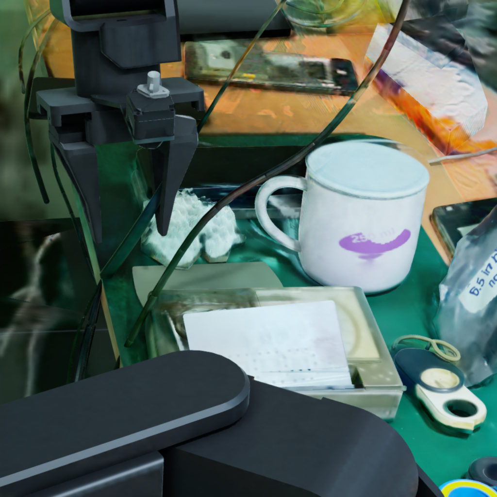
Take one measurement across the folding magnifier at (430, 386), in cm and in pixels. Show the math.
True size ≈ 3.9 cm
Opposite edges: (408, 398), (462, 372)
Size in pixels = √((462 - 408)² + (398 - 372)²) = 60 px
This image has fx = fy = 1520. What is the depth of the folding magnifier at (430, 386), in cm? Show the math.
Depth = focal length × true size / size in pixels = 1520 × 3.9 / 60 = 98.8 cm
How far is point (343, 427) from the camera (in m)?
0.578
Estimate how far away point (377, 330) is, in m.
0.990
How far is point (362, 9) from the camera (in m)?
1.528
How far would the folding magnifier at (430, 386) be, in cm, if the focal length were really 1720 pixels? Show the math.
Depth = focal length × true size / size in pixels = 1720 × 3.9 / 60 = 111.8 cm
